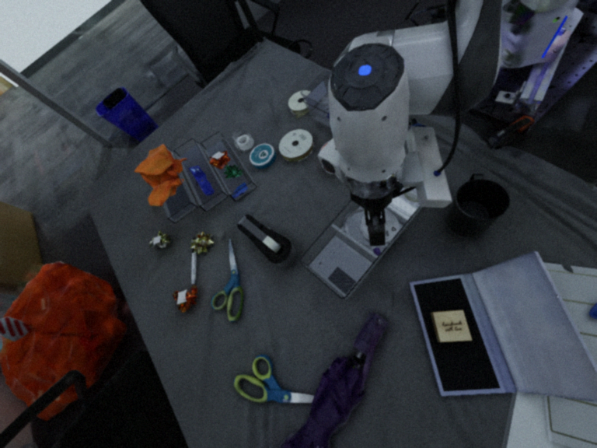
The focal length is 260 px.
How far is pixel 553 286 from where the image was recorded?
0.371 meters

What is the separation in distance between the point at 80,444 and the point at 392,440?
1038 millimetres

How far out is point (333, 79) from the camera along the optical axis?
0.844ft

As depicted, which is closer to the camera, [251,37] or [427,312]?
[427,312]

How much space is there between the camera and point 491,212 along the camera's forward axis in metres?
0.502

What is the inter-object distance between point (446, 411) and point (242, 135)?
2.684 feet

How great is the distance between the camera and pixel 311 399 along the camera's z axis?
1.615ft

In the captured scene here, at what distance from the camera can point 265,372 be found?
541mm

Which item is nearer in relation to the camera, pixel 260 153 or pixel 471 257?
pixel 471 257

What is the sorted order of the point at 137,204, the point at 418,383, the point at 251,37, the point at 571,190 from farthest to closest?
the point at 251,37 → the point at 137,204 → the point at 571,190 → the point at 418,383

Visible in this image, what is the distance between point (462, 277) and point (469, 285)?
0.021 m

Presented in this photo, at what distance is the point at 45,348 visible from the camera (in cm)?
123.0

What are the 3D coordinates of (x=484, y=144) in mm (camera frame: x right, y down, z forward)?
(421, -180, 586)

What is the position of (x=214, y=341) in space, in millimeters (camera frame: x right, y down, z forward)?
(-195, 270, 599)

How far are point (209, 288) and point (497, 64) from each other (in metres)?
0.667

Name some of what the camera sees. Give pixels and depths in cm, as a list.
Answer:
- white ribbon spool (301,144): 73.0 cm
- black cup (474,204): 52.4 cm
- purple umbrella (333,404): 43.2 cm
- clear tray (211,206): 70.0 cm

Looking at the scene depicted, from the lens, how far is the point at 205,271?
680mm

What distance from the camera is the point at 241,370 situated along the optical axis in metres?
0.556
